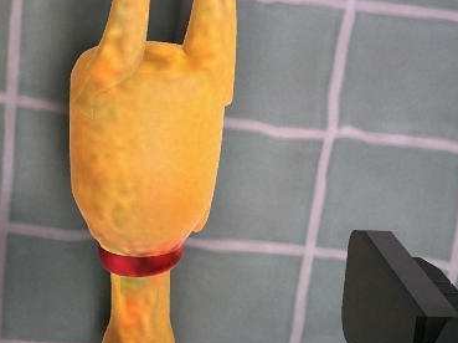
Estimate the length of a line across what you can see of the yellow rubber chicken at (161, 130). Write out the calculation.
True size ≈ 4.1 cm
Opposite edges: (69, 124), (221, 134)
Size in pixels = √((221 - 69)² + (134 - 124)²) = 152 px
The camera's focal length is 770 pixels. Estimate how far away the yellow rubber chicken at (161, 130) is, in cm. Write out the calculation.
Depth = focal length × true size / size in pixels = 770 × 4.1 / 152 = 20.8 cm
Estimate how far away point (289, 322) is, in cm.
25.0
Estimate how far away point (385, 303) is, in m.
0.125
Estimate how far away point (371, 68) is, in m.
0.232
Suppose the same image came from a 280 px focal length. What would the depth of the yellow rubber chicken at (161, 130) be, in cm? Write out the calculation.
Depth = focal length × true size / size in pixels = 280 × 4.1 / 152 = 7.6 cm
